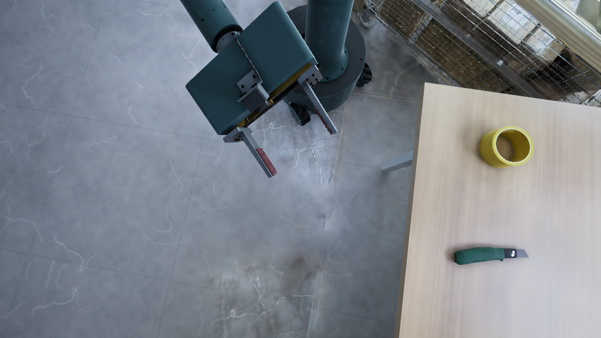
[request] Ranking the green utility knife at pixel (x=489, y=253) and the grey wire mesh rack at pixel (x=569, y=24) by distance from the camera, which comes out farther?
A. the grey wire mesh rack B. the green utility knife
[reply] A. the grey wire mesh rack
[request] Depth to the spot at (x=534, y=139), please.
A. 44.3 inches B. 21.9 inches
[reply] B. 21.9 inches
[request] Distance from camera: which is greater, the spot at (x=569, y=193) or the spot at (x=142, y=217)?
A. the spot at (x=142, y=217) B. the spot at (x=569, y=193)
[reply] A. the spot at (x=142, y=217)
